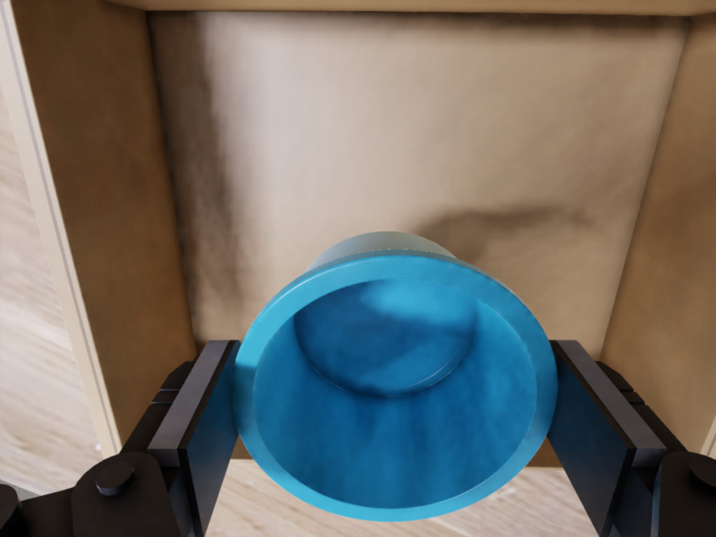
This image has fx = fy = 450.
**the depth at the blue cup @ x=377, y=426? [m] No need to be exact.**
0.14 m

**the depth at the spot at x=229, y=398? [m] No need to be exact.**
0.10 m

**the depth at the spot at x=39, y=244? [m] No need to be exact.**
0.20 m

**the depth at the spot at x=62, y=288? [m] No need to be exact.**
0.13 m

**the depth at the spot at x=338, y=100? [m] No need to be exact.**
0.17 m

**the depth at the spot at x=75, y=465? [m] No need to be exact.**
0.25 m

